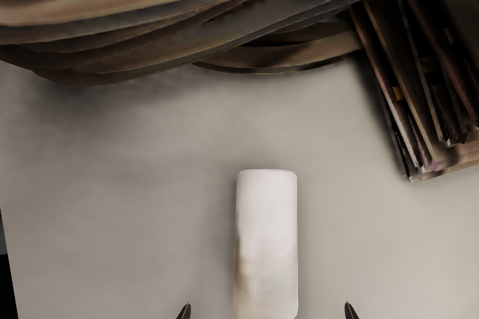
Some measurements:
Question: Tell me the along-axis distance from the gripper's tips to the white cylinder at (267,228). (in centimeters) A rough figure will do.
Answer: About 2 cm

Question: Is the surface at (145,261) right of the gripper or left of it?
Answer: Left

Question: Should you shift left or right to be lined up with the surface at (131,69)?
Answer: Left

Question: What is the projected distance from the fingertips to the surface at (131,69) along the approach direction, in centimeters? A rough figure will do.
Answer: About 7 cm

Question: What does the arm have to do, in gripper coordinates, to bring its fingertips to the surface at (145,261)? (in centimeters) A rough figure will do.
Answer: Left: 8 cm / down: 2 cm / forward: 3 cm

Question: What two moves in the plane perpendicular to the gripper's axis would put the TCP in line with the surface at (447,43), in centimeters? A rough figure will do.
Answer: Right: 9 cm / up: 10 cm

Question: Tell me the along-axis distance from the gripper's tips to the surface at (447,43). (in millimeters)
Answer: About 63 mm

